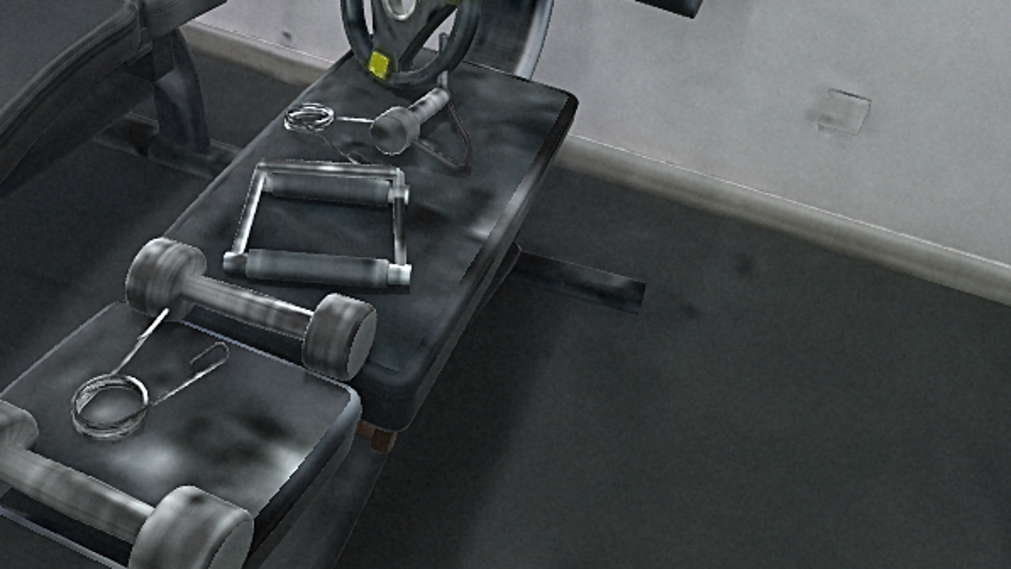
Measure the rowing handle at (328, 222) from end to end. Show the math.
Actual span ≈ 17.3 cm
Edges: (240, 218), (404, 227)
Apparent span = √((404 − 240)² + (227 − 218)²) = 164 px
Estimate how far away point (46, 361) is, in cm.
93.2
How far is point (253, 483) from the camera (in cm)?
85.7
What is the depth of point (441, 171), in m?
1.289
